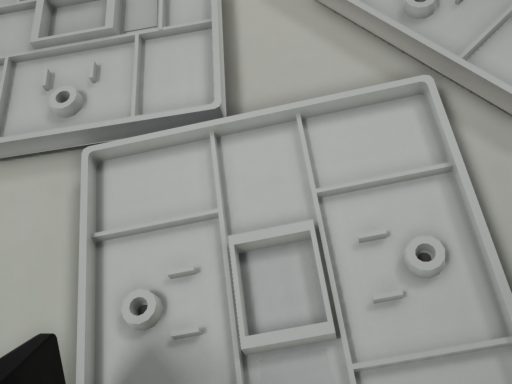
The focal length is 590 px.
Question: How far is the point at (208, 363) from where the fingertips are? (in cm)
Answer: 2.4 centimeters

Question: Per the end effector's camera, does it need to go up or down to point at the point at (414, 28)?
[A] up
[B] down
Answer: [A] up

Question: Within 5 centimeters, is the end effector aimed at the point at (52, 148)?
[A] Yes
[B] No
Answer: [B] No

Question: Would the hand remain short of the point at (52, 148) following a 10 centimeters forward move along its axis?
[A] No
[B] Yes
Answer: [A] No

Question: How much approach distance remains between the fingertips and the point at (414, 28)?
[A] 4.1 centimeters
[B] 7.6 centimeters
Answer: [B] 7.6 centimeters

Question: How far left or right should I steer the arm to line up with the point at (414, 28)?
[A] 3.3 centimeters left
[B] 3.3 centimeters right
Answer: [B] 3.3 centimeters right

